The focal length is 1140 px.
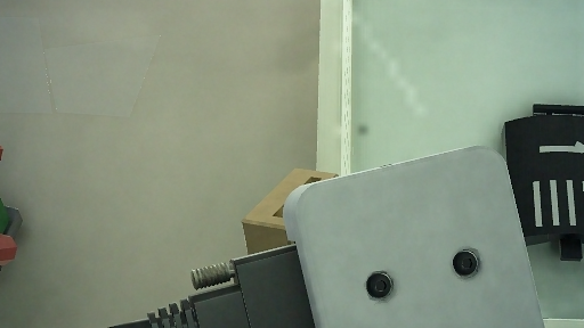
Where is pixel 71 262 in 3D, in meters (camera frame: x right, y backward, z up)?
(-0.106, -0.544, -0.047)

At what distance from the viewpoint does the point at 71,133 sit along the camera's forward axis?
0.58 metres

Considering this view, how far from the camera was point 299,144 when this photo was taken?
577mm

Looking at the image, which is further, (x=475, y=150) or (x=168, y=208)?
(x=168, y=208)

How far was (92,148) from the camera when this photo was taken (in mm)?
576

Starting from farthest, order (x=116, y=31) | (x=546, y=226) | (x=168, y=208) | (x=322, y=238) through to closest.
1. (x=116, y=31)
2. (x=168, y=208)
3. (x=546, y=226)
4. (x=322, y=238)

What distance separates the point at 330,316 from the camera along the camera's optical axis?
0.788 feet

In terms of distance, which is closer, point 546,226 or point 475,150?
point 475,150

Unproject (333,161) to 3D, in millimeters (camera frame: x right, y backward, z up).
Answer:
(16, -448, 1)

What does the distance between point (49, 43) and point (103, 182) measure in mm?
92

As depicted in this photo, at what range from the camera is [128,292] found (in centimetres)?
53.7

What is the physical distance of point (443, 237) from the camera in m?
0.25

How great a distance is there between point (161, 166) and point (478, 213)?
34.0 centimetres

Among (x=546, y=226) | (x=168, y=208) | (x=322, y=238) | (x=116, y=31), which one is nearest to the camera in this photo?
(x=322, y=238)

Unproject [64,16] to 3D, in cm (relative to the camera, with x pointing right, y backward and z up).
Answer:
(-12.3, -61.7, 8.0)

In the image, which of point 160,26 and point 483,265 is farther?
point 160,26

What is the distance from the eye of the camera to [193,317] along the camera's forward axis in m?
0.24

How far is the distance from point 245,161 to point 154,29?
0.10 m

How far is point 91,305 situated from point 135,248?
0.114ft

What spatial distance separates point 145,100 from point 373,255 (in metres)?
0.36

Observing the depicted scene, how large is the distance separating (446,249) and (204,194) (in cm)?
32.6

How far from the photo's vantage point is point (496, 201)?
249 millimetres

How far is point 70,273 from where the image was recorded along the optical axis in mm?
541
